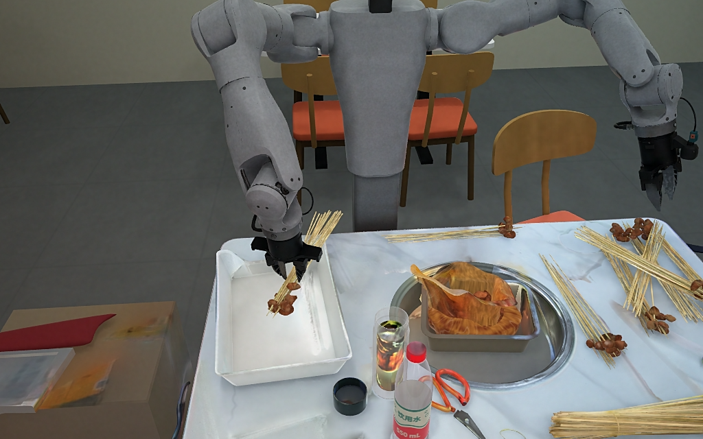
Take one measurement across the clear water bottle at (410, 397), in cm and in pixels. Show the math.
Actual span ~ 6.1 cm
Edge pixels: (394, 397), (431, 399)
Span in the image = sqrt((431 - 394)**2 + (399 - 397)**2) = 37 px
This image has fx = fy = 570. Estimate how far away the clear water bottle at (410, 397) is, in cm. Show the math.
Distance = focal length * actual span / span in the image = 570 * 6.1 / 37 = 94.0 cm
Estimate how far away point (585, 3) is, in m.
1.276
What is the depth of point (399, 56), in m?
1.296
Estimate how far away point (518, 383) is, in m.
1.107
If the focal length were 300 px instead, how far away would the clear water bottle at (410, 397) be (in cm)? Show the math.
Distance = focal length * actual span / span in the image = 300 * 6.1 / 37 = 49.5 cm
